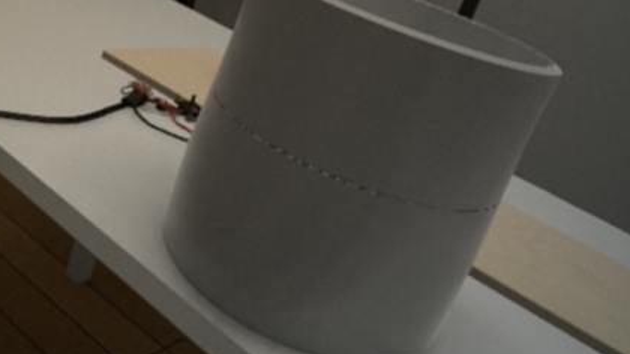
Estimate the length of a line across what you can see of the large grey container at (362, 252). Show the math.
Actual size ≈ 22.6 cm
Edge pixels: (199, 113), (490, 226)
Size in pixels = √((490 - 199)² + (226 - 113)²) = 312 px
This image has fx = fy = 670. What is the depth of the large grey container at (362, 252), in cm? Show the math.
Distance from the camera = focal length × actual size / size in pixels = 670 × 22.6 / 312 = 48.5 cm
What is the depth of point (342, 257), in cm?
44.7
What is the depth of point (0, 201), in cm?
185.9
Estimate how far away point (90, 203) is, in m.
0.57
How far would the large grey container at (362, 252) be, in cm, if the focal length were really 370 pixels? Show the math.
Distance from the camera = focal length × actual size / size in pixels = 370 × 22.6 / 312 = 26.8 cm
